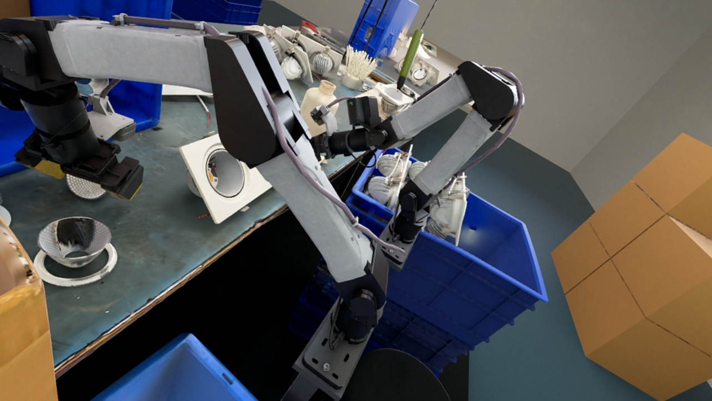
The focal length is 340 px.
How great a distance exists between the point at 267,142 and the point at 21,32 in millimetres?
271

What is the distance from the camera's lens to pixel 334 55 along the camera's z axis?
150.3 cm

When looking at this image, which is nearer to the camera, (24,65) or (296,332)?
(24,65)

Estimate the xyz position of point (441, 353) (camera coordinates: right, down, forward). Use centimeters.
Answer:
(30.4, 54.5, 119.4)

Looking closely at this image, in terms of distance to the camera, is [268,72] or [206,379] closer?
[268,72]

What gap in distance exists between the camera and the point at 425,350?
1218 millimetres

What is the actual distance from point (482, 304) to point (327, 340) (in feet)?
2.277

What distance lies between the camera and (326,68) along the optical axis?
149.7 centimetres

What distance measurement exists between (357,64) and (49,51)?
1372 millimetres

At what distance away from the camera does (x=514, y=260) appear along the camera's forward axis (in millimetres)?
1222

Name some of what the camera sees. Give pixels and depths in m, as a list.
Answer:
- white trim ring [95,277]: 0.458 m
- silver reflector [98,236]: 0.482 m

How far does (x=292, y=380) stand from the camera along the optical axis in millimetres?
1202

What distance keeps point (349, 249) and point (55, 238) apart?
0.398 metres

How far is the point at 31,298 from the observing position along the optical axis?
0.214 meters

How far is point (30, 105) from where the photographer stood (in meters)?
0.386

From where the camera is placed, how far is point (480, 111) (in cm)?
61.1

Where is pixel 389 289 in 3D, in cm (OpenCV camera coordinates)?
(11.1, 29.7, 112.3)

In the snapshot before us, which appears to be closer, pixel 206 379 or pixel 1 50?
pixel 1 50
